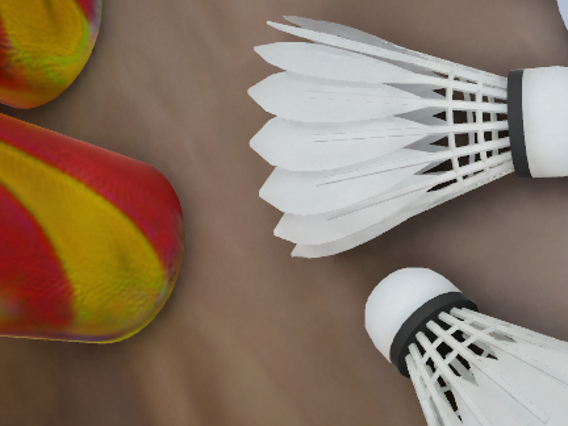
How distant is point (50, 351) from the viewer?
0.30m

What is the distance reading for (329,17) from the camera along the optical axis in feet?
0.87

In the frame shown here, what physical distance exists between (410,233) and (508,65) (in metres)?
0.05

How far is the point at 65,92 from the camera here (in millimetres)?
324

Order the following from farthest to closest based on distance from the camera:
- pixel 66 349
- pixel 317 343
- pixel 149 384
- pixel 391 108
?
pixel 66 349
pixel 149 384
pixel 317 343
pixel 391 108

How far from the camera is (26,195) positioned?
22.9 centimetres

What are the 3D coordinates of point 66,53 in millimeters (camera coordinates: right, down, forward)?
(-76, -56, 312)

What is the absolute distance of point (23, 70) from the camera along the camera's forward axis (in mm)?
307

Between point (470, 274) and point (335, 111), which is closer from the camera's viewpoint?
point (335, 111)

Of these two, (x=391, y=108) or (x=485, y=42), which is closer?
(x=391, y=108)

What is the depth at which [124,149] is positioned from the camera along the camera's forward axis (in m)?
0.30

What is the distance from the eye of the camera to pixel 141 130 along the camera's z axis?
300 millimetres

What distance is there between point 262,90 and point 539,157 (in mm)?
67

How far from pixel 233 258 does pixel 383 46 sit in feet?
0.28

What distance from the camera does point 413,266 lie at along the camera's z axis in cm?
23.6

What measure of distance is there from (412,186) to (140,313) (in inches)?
4.23

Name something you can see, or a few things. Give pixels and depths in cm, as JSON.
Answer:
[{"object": "shuttlecock tube", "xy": [51, 239], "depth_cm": 23.6}]

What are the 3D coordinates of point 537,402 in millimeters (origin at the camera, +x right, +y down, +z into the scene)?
(50, 37, 167)
